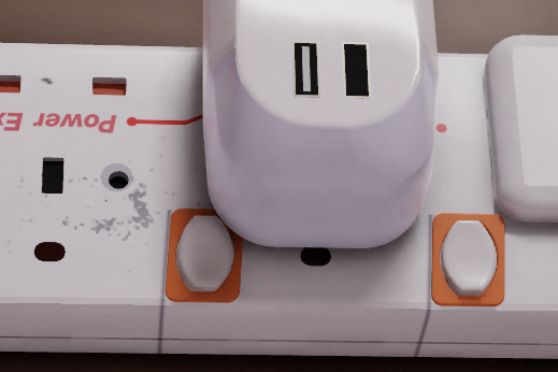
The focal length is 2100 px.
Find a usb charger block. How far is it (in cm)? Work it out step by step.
Pixel: (323, 24)
Opposite edges: (203, 90), (436, 90)
Apparent size = 436 - 203 = 233 px
Physical size ≈ 4.7 cm
Distance from the camera = focal length * physical size / apparent size = 2100 * 4.7 / 233 = 42.4 cm
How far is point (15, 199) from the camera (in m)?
0.43
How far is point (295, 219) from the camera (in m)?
0.41
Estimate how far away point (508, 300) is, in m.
0.43
